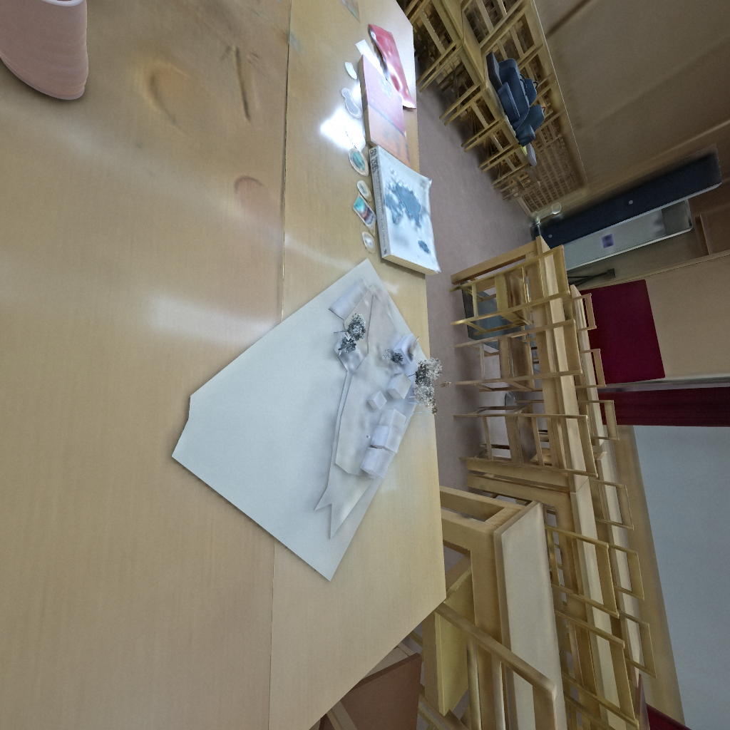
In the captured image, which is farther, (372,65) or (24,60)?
(372,65)

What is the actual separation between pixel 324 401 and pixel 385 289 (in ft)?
1.030

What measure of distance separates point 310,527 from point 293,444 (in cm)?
13.5

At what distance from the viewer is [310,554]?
407 mm

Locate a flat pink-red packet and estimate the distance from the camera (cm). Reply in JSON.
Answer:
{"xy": [395, 65], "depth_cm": 77.0}

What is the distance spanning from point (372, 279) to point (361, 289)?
0.053 metres

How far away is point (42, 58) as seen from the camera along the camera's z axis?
0.812 feet

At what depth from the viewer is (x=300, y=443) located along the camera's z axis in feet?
1.376

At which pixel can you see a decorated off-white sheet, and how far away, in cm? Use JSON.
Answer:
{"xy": [293, 417], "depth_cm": 41.7}

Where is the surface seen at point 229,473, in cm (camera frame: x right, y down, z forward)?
(-18.2, 14.6, 34.6)

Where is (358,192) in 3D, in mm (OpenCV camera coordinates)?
(-14, -402, 599)

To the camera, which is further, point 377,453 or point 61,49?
point 377,453

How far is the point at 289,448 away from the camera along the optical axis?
16.00 inches

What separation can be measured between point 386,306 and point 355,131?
43.1cm

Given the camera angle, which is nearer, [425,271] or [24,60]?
[24,60]

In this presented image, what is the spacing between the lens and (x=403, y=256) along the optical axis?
631 mm

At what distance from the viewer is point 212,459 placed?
1.100 feet

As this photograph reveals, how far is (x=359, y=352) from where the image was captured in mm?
527

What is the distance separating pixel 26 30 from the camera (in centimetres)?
22.8
